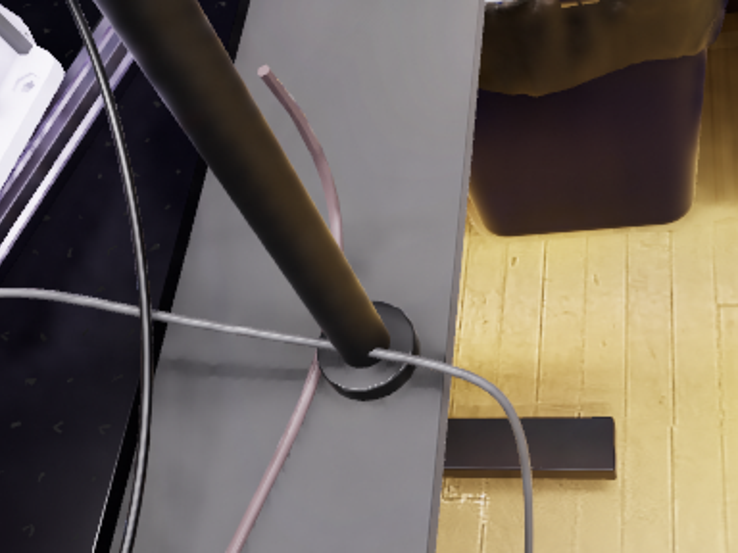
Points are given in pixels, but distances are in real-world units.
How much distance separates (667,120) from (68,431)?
0.909m

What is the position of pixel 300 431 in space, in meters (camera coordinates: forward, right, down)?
(0.445, -0.031, 0.071)

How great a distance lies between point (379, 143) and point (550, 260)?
36.80 inches

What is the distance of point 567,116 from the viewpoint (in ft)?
3.871

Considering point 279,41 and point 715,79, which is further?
point 715,79

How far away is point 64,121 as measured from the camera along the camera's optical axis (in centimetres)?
54.5

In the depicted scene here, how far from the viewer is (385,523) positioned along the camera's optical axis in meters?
0.411

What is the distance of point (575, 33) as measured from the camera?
103.7cm

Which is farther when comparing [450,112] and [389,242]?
[450,112]

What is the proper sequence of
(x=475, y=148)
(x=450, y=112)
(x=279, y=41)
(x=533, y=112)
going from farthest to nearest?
(x=475, y=148) > (x=533, y=112) > (x=279, y=41) > (x=450, y=112)

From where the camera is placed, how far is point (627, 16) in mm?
1004

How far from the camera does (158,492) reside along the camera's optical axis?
45.0 cm

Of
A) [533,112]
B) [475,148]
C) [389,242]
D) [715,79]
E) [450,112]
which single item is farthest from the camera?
[715,79]

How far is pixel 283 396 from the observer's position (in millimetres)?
457

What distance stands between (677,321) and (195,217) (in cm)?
93.8

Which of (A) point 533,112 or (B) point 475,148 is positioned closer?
(A) point 533,112

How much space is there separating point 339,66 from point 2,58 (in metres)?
0.187

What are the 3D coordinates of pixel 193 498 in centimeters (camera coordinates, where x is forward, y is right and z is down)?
(44.3, -8.1, 10.2)

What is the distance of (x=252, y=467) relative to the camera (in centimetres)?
44.2

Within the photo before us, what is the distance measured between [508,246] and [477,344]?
16.7cm

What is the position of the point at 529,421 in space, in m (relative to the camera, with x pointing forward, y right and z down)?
(1.213, 0.202, 0.182)

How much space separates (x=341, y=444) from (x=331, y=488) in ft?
0.068

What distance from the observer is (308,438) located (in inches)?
17.39
